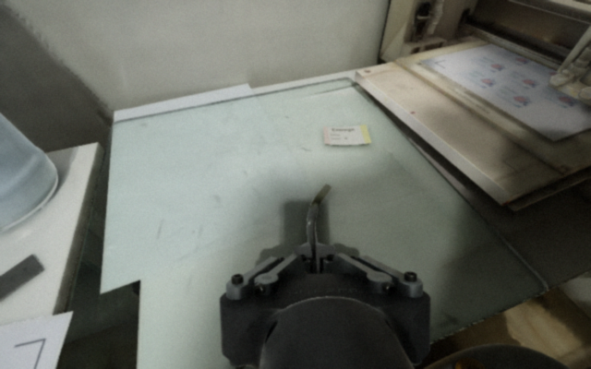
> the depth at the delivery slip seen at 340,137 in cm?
34.0
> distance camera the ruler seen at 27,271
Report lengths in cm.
23.1
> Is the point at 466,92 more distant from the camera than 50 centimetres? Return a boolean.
False
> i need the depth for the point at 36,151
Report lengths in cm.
27.9
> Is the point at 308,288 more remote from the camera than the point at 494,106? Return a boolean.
False
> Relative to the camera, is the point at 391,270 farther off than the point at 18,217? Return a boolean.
False
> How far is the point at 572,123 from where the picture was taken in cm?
29.0
